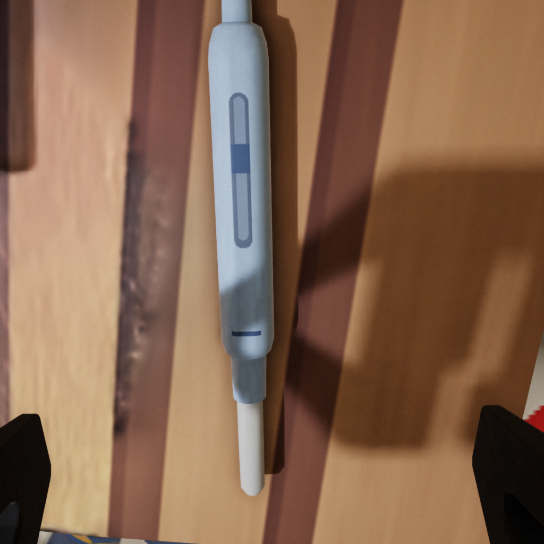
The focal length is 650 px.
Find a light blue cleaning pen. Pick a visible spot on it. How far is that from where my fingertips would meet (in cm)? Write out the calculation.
Where the fingertips would meet: pixel (262, 435), depth ≈ 11.5 cm
Light blue cleaning pen: pixel (252, 338), depth ≈ 14.3 cm
Forward = object depth - fingertip depth = 14.3 - 11.5 = 2.8 cm
Right of the fingertips ≈ -0.3 cm
Down from the fingertips ≈ -1.5 cm
Straight-line distance = sqrt(forward^2 + right^2 + down^2) = sqrt(2.8^2 + (-0.3)^2 + (-1.5)^2) = 3.2 cm
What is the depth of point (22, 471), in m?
0.10
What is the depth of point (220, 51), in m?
0.12
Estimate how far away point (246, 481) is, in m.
0.16
